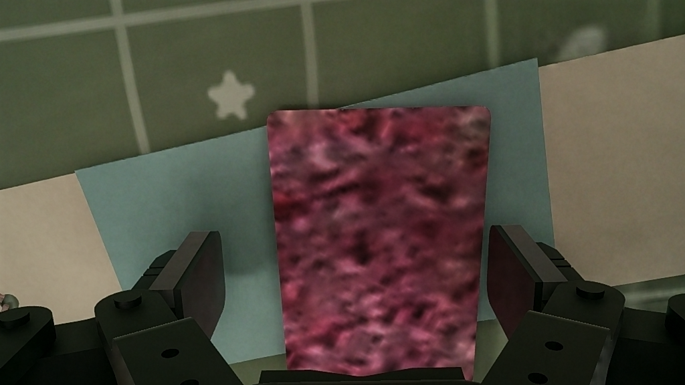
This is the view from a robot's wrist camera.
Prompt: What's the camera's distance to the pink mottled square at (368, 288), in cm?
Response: Roughly 16.9 centimeters.

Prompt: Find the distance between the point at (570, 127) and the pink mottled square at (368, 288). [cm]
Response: 7.1 centimeters or so.

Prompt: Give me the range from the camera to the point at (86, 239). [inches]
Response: I'd say 6.6 inches.

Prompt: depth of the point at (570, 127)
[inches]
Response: I'd estimate 6.3 inches.

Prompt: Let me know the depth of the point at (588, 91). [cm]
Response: Maybe 15.7 centimeters.

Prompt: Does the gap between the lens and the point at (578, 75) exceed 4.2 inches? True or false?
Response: True.

